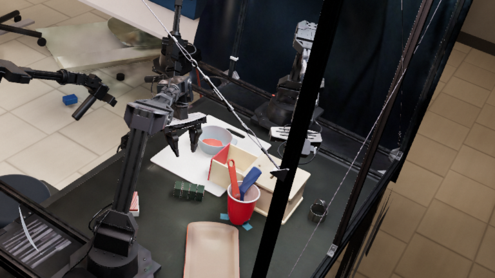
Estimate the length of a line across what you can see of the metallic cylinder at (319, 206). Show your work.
True span ≈ 8.0 cm
Endpoints: (314, 222), (323, 198)
Span in the image = √((323 − 314)² + (222 − 198)²) = 26 px
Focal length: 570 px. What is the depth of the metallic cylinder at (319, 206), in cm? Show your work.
Distance from the camera = focal length × true span ÷ span in the image = 570 × 8.0 ÷ 26 = 175.4 cm
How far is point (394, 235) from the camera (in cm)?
291.5
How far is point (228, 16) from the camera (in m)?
2.31
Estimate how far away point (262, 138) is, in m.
2.08
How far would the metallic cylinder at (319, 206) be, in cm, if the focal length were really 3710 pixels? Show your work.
Distance from the camera = focal length × true span ÷ span in the image = 3710 × 8.0 ÷ 26 = 1141.5 cm
